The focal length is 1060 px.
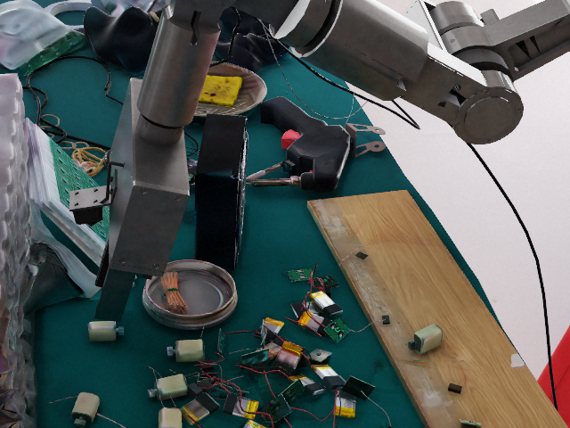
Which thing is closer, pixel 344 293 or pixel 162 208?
pixel 162 208

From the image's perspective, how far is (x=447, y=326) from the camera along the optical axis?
101.9 centimetres

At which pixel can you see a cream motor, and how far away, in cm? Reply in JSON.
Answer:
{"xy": [107, 332], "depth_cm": 97.1}

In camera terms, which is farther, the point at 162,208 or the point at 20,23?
the point at 20,23

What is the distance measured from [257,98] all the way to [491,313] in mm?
460

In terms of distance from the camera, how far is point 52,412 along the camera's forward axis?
904mm

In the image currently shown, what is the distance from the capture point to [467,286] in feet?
3.515

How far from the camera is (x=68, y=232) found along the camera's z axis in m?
0.989

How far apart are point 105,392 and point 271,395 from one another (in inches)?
5.70

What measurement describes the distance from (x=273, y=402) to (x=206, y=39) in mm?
319

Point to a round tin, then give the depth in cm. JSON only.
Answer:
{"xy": [212, 287], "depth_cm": 105.2}

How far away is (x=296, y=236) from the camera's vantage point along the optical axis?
3.728 feet

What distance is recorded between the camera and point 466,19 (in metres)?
1.010

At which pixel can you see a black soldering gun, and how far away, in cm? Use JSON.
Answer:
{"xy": [309, 152], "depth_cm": 122.2}

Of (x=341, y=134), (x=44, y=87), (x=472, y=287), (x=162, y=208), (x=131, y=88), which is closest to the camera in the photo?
(x=162, y=208)

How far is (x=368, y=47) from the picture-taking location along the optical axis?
86.0cm

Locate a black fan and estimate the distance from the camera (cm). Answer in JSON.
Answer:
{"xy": [224, 223], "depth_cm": 104.5}

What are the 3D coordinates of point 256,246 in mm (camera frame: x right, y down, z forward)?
(-30, 34, 1117)

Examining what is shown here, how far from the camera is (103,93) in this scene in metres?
1.361

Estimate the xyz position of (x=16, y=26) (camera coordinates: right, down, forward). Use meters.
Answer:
(-0.351, -0.245, 1.389)

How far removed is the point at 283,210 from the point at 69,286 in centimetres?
27.2
